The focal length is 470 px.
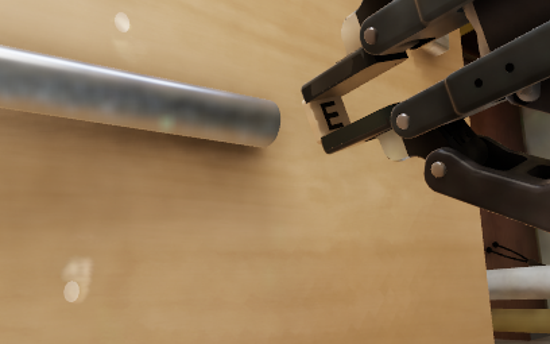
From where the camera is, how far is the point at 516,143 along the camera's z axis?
6.076 ft

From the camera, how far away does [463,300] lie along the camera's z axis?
29.1 centimetres

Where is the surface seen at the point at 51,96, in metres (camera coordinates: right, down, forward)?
(-0.071, -0.024, 0.162)

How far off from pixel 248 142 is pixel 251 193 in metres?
0.026

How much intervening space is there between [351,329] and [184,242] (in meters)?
0.100

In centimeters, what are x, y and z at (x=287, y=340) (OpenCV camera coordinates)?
(0.7, 7.9, 21.4)

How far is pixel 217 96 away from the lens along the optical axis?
7.73 inches

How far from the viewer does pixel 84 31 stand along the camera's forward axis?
197 mm

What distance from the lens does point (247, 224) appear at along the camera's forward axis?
217mm

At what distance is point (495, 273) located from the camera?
1.883 ft

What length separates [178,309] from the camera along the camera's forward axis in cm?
19.0

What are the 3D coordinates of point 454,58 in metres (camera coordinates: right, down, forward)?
(0.135, -0.083, 0.346)

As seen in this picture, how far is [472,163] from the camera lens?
0.136 m

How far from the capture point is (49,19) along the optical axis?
19.1cm
